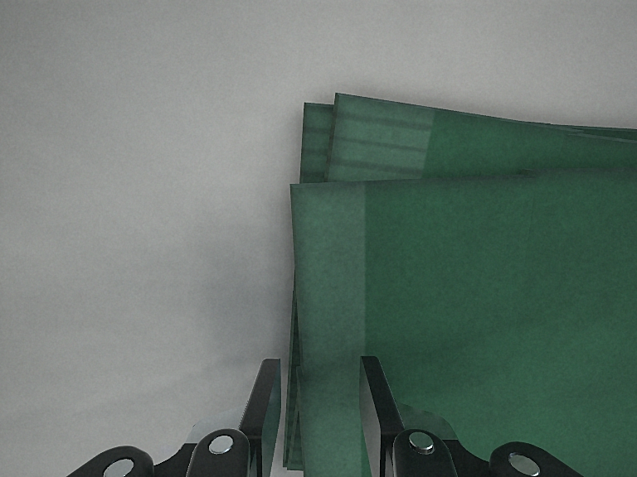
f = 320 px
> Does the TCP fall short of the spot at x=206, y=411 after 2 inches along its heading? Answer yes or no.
No
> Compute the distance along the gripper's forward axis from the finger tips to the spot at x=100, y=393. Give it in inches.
0.6 inches
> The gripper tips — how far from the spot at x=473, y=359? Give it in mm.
59 millimeters
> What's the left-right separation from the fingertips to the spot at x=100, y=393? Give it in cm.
9.2 centimeters to the left
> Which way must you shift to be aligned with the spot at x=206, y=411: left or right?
Left
